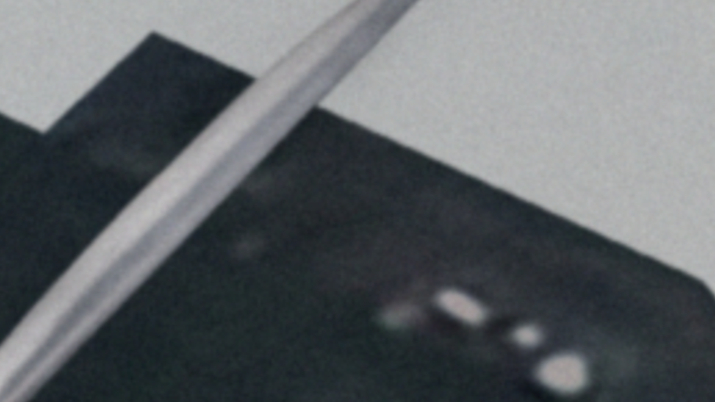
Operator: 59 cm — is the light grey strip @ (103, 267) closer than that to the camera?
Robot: yep
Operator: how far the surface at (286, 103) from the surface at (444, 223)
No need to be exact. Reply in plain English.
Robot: The distance is about 3 cm.
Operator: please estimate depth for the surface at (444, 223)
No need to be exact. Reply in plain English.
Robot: 30 cm.
